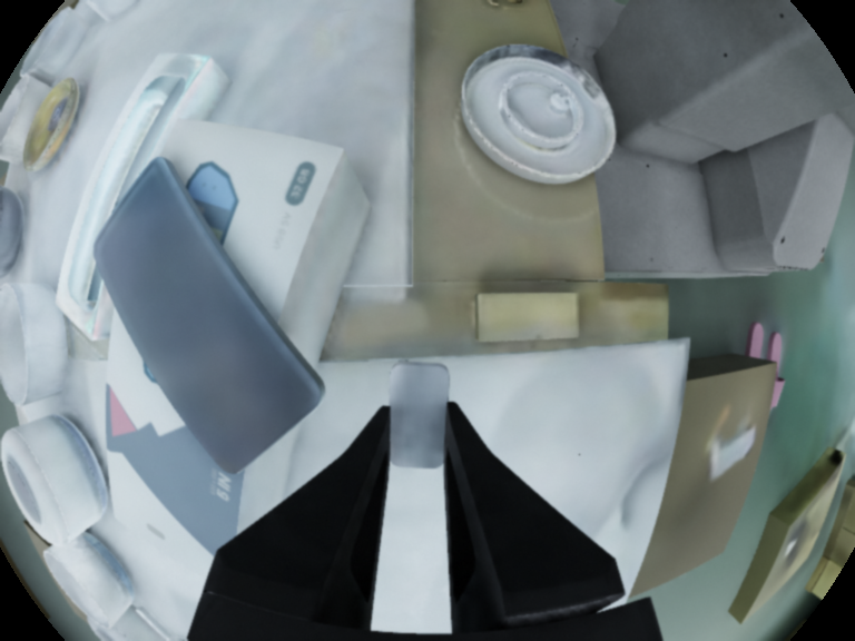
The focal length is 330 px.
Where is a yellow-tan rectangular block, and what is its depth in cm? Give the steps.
Position in the image: (495, 309)
Edges: (526, 292), (527, 339)
Size in the image = sqrt((527 - 526)**2 + (339 - 292)**2) = 47 px
True size ~ 3.3 cm
Distance = focal length * true size / size in the image = 330 * 3.3 / 47 = 23.2 cm
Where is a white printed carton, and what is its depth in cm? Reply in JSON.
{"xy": [300, 224], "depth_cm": 12.8}
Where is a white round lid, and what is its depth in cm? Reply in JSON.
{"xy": [516, 110], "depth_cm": 22.5}
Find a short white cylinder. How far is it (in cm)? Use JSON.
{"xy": [78, 459], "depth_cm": 19.2}
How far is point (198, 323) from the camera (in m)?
0.120
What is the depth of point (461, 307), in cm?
23.8
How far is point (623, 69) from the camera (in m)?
0.282
